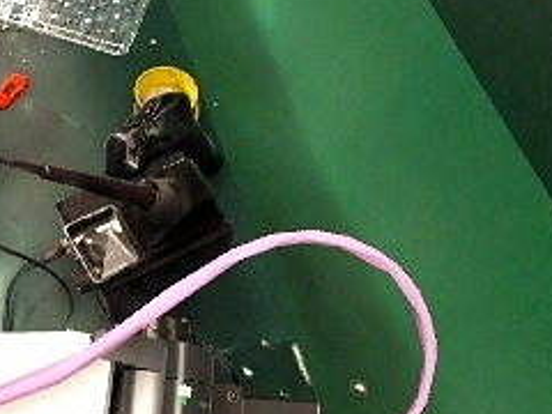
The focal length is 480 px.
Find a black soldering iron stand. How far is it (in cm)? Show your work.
Position in the image: (182, 189)
Edges: (78, 257), (211, 188)
Apparent size = √((211 - 78)² + (257 - 188)²) = 150 px
True size ≈ 14.0 cm
Distance = focal length × true size / apparent size = 480 × 14.0 / 150 = 44.8 cm
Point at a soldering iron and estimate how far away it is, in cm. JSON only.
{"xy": [90, 182], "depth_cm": 35.0}
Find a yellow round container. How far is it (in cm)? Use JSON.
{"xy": [157, 79], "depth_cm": 63.8}
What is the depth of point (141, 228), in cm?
45.4
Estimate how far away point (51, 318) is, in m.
0.529
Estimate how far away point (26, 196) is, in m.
0.580
